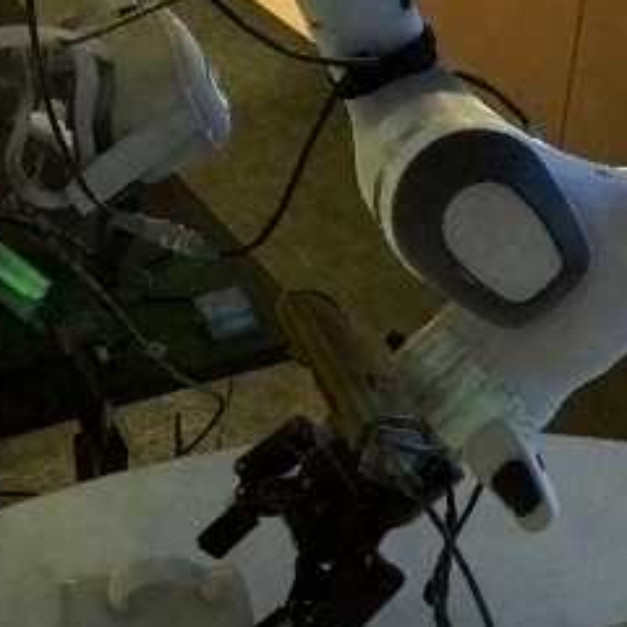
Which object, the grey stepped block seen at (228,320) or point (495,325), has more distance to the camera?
The grey stepped block seen at (228,320)
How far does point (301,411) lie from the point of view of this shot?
About 216.6 cm
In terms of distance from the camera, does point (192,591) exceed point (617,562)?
No
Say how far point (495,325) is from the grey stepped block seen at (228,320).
About 41.9 cm
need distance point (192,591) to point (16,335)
About 35.7 cm
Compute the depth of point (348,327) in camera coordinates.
About 70.6 cm
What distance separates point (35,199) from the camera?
About 92.6 cm
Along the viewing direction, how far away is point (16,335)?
About 101.9 cm
